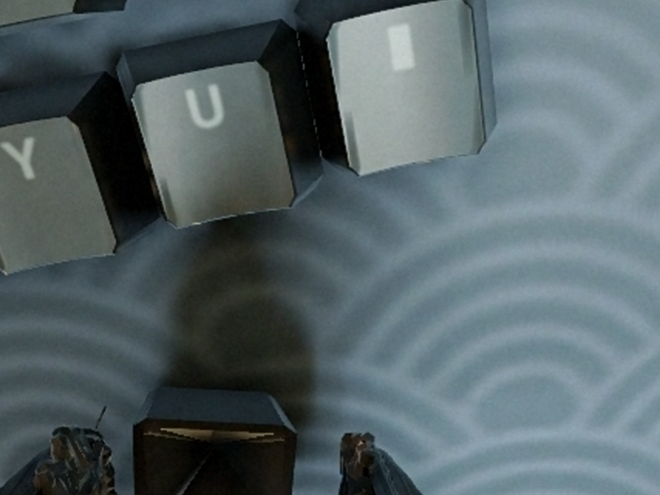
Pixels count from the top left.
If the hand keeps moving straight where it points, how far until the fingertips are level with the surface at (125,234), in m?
0.008 metres

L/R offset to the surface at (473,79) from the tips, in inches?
right by 0.9 inches

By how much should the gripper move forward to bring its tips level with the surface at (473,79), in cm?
0.7 centimetres

